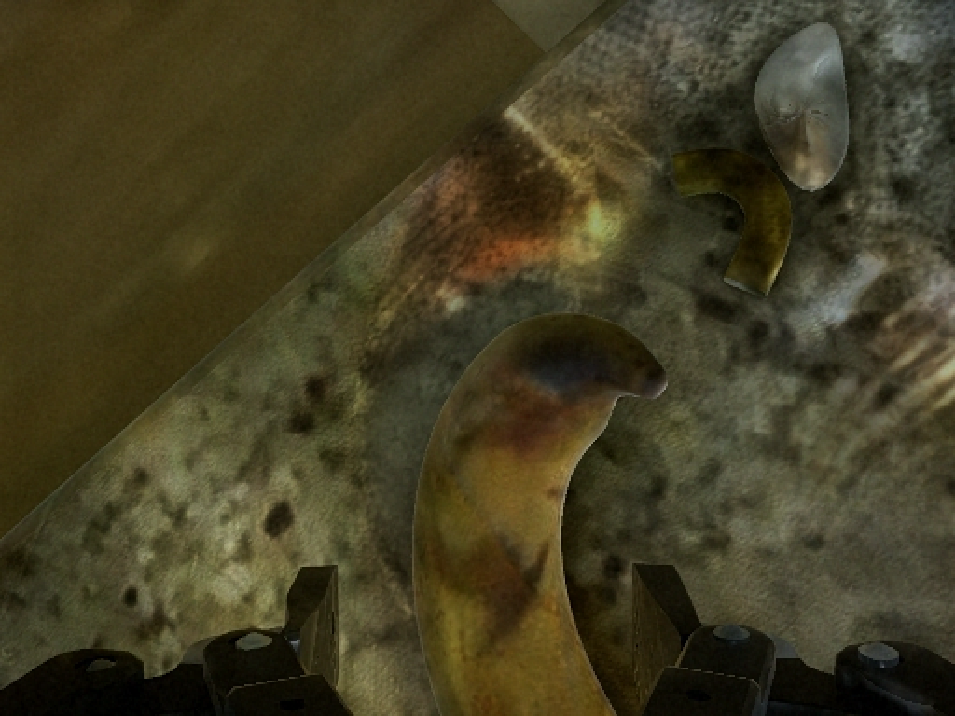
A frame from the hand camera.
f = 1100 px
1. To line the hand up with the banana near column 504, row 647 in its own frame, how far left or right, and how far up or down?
0.1 inches right, 0.7 inches down
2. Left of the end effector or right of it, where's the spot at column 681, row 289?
Right
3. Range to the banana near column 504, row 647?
9.0 inches
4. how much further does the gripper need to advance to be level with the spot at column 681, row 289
3.2 inches
